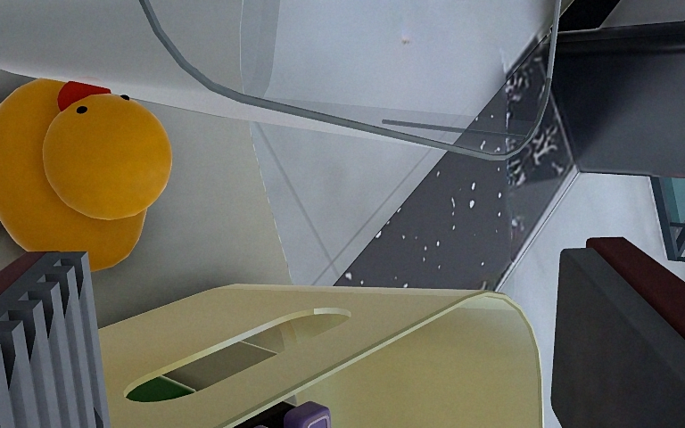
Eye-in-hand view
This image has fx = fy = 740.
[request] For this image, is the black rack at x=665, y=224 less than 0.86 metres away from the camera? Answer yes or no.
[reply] no
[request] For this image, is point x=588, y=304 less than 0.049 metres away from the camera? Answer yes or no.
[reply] no
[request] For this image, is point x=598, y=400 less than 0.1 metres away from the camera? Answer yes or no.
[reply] yes
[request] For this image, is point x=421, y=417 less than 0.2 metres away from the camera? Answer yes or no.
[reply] no
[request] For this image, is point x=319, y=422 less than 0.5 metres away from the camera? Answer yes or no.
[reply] yes
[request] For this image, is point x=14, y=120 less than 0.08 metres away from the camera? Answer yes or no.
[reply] no
